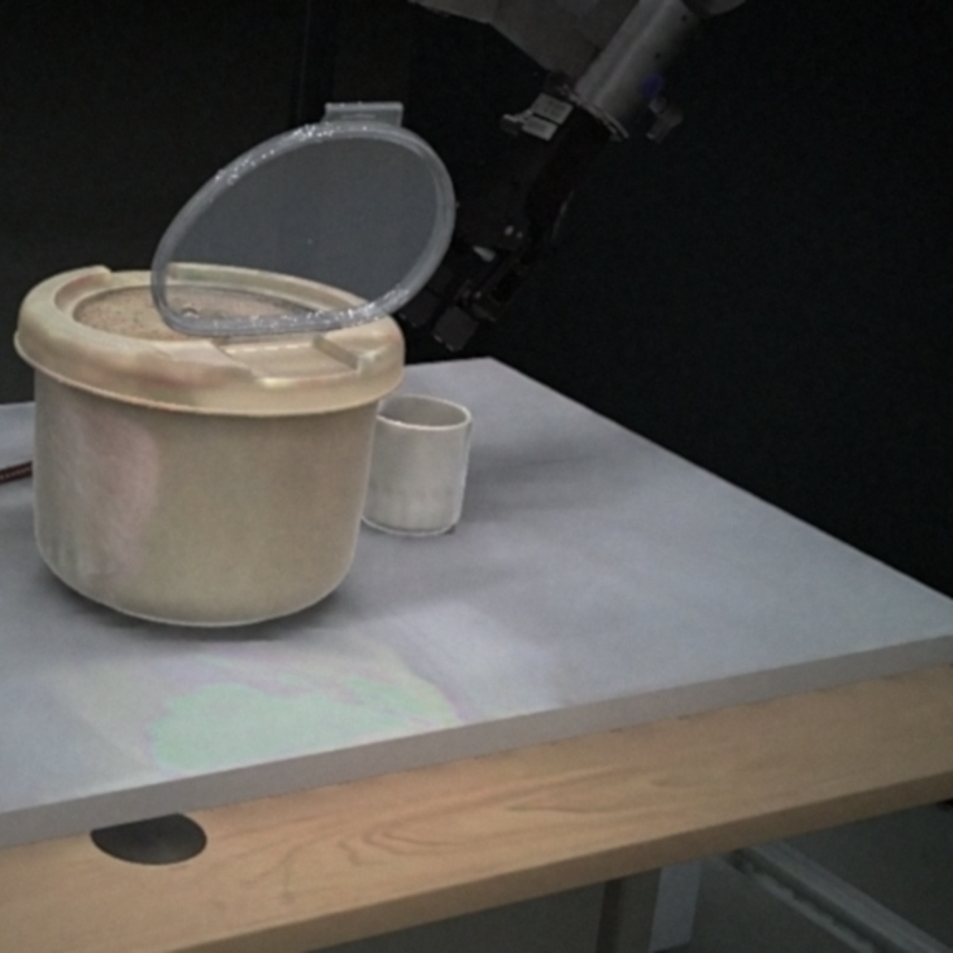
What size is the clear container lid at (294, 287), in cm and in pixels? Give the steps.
Actual size ≈ 19.4 cm
Opposite edges: (118, 400), (451, 188)
Size in the image = √((451 − 118)² + (400 − 188)²) = 395 px
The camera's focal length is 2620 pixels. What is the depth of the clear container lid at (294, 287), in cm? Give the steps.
Distance from the camera = focal length × actual size ÷ size in the image = 2620 × 19.4 ÷ 395 = 128.7 cm
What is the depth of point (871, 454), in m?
2.800
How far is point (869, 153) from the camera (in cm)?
273.3
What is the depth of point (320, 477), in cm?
132.9
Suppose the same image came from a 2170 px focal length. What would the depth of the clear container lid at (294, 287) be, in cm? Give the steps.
Distance from the camera = focal length × actual size ÷ size in the image = 2170 × 19.4 ÷ 395 = 106.6 cm
